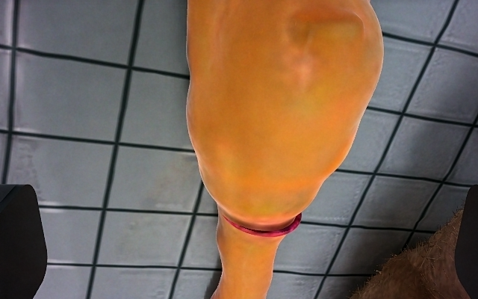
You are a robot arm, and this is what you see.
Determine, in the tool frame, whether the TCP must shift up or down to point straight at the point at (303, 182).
down
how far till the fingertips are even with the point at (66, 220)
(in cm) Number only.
11.3
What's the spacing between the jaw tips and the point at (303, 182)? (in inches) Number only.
3.6
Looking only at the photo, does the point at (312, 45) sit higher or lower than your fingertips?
Higher.
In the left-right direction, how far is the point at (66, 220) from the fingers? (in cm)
8.7 to the left
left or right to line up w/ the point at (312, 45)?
right
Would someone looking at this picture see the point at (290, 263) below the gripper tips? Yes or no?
Yes.
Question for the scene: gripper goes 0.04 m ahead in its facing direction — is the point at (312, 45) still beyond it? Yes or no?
Yes.
